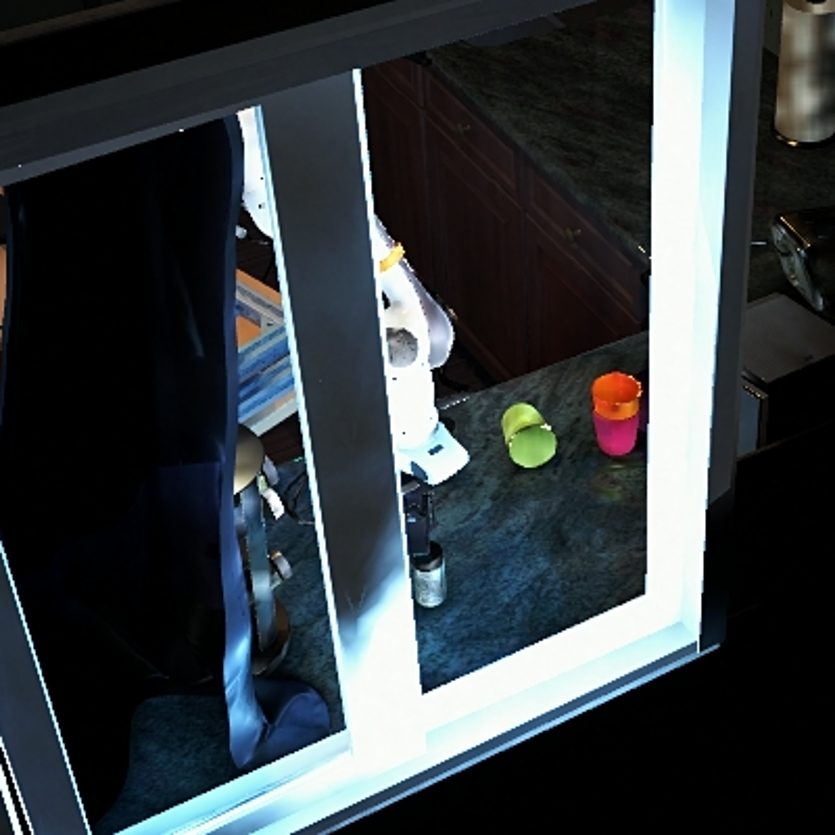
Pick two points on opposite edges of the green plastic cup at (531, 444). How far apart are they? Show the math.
Real span ≈ 10.1 cm
Edge pixels: (513, 407), (542, 465)
Span in the image = √((542 − 513)² + (465 − 407)²) = 65 px
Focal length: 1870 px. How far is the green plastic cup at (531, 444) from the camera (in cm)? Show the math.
Distance from the camera = focal length × real span ÷ span in the image = 1870 × 10.1 ÷ 65 = 290.6 cm
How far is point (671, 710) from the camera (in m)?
2.737
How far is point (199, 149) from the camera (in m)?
1.854
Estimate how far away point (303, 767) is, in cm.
233.8
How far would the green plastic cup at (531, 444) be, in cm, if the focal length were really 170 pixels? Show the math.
Distance from the camera = focal length × real span ÷ span in the image = 170 × 10.1 ÷ 65 = 26.4 cm
